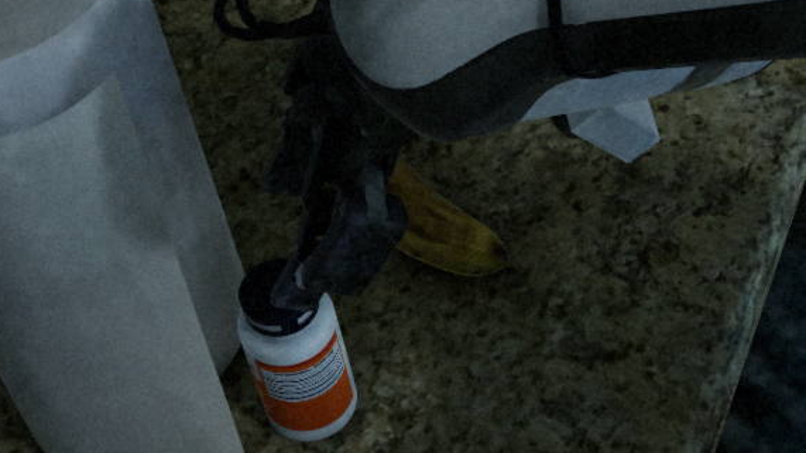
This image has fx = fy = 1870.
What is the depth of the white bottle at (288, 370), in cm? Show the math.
Actual size ≈ 4.9 cm
Edges: (254, 380), (347, 355)
Apparent size = √((347 - 254)² + (380 - 355)²) = 96 px
Depth = focal length × actual size / apparent size = 1870 × 4.9 / 96 = 95.4 cm
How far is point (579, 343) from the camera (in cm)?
100.5
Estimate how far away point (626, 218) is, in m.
1.056
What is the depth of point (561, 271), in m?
1.038
